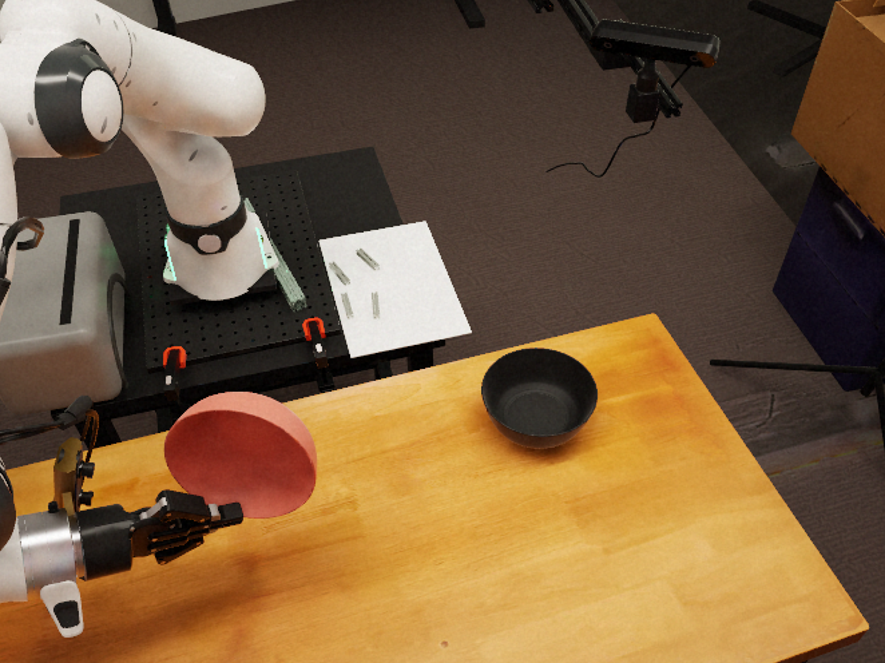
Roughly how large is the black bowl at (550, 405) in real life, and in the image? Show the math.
Physical size ~ 17.0 cm
Opposite edges: (499, 356), (577, 434)
Size in the image = sqrt((577 - 499)**2 + (434 - 356)**2) = 110 px
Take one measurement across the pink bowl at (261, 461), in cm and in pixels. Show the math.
Physical size ~ 16.9 cm
Opposite edges: (169, 429), (316, 476)
Size in the image = sqrt((316 - 169)**2 + (476 - 429)**2) = 154 px
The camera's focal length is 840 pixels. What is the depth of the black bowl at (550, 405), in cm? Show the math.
Depth = focal length * physical size / size in the image = 840 * 17.0 / 110 = 129.8 cm
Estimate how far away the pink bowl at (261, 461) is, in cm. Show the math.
Depth = focal length * physical size / size in the image = 840 * 16.9 / 154 = 92.2 cm
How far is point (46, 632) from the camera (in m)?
1.031
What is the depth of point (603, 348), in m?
1.355
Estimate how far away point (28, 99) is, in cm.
79.4
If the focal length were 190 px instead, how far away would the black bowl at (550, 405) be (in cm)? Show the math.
Depth = focal length * physical size / size in the image = 190 * 17.0 / 110 = 29.4 cm
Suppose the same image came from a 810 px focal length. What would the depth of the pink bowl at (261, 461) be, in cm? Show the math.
Depth = focal length * physical size / size in the image = 810 * 16.9 / 154 = 88.9 cm
